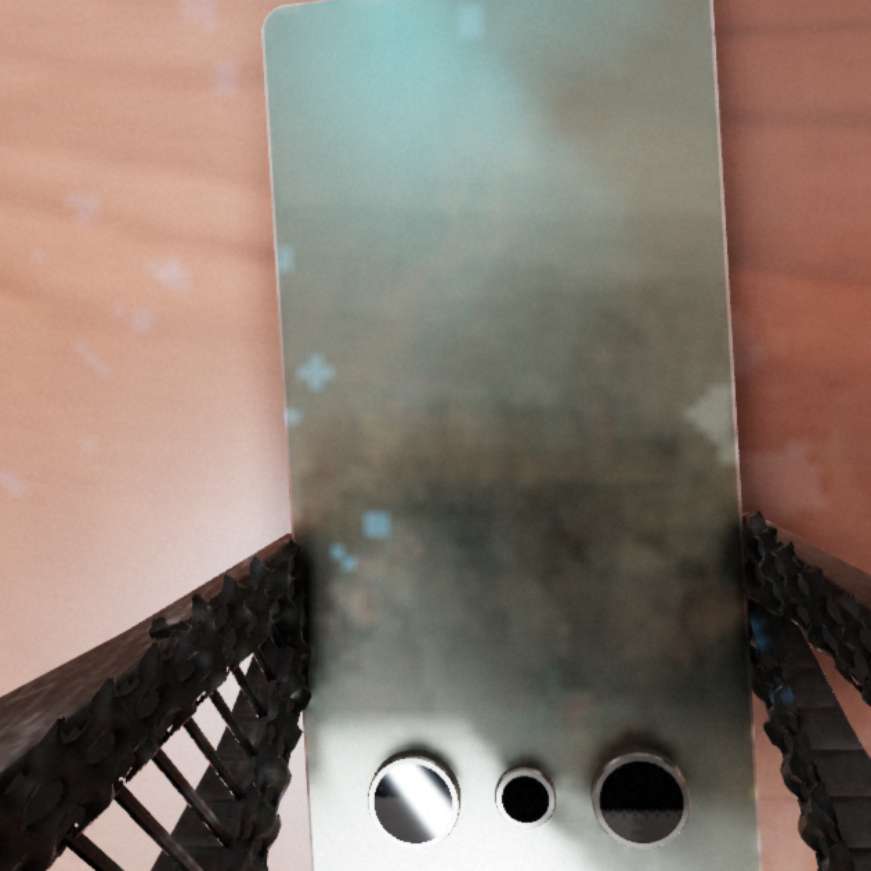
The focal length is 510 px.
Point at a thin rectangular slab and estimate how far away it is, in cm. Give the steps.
Pixel: (539, 682)
Opposite edges: (287, 466), (737, 440)
Span in the image = √((737 - 287)² + (466 - 440)²) = 451 px
Actual span ≈ 7.7 cm
Depth = focal length · actual span / span in the image = 510 · 7.7 / 451 = 8.7 cm
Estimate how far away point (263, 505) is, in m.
0.112
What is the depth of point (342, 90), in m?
0.089
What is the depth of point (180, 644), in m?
0.061
